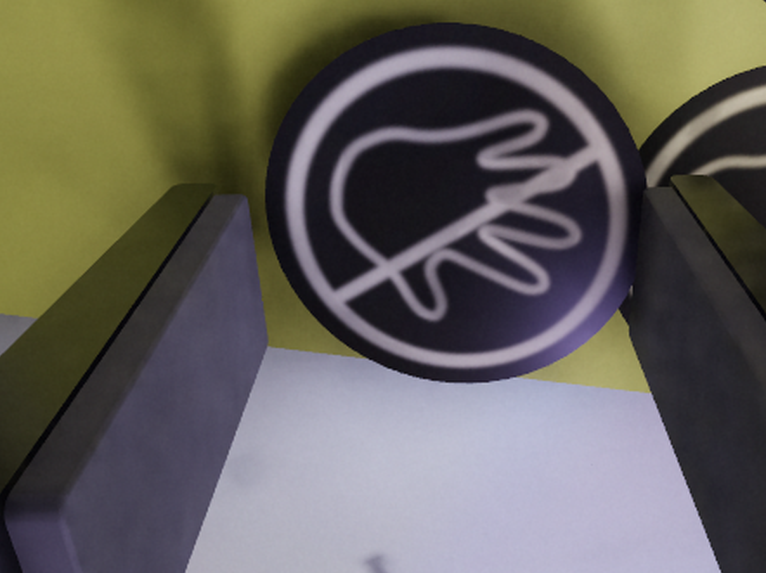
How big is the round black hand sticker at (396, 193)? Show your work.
Physical span ~ 3.9 cm
Edges: (265, 176), (639, 227)
Span in the image = sqrt((639 - 265)**2 + (227 - 176)**2) = 377 px
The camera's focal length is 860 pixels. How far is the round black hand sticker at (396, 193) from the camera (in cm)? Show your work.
Depth = focal length * physical span / span in the image = 860 * 3.9 / 377 = 8.9 cm
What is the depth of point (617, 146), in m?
0.08
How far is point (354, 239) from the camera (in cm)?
9.1
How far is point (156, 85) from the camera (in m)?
0.09
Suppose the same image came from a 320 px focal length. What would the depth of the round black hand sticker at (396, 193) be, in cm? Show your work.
Depth = focal length * physical span / span in the image = 320 * 3.9 / 377 = 3.3 cm
